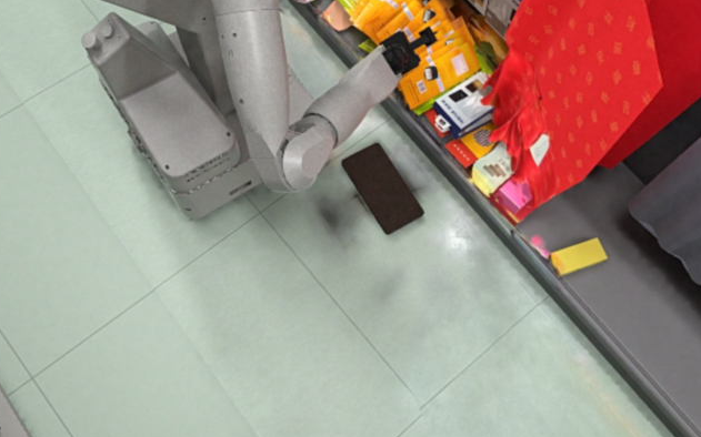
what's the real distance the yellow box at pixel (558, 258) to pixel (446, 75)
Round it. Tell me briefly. They're about 2 ft apart.
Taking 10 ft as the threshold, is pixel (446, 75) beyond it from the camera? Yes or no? no
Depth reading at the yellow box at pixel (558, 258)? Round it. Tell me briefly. 6 ft from the camera.
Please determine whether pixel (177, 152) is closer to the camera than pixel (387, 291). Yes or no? yes
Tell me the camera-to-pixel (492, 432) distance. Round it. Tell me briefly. I'd say 6 ft.
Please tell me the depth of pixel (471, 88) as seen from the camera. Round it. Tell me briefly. 6 ft from the camera.
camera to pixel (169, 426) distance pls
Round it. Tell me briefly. About 6 ft from the camera.
